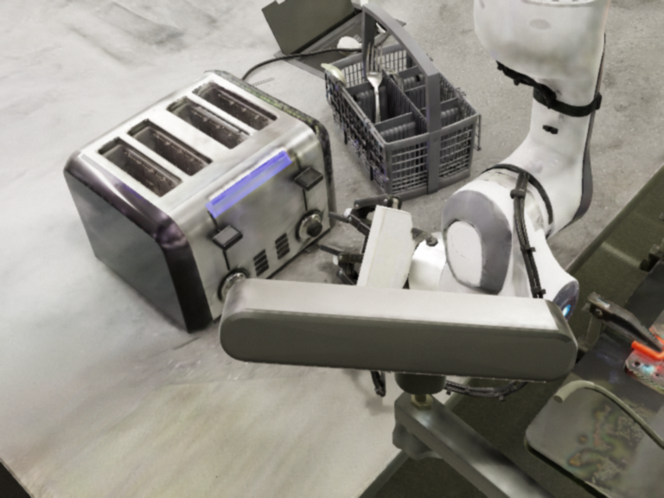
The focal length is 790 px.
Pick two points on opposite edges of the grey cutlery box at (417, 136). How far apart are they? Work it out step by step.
Physical size ≈ 25.9 cm
Endpoints: (357, 53), (452, 185)
Size in the image = √((452 - 357)² + (185 - 53)²) = 163 px
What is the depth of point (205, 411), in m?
0.944
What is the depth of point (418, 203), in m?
1.162
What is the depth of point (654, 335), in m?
0.941
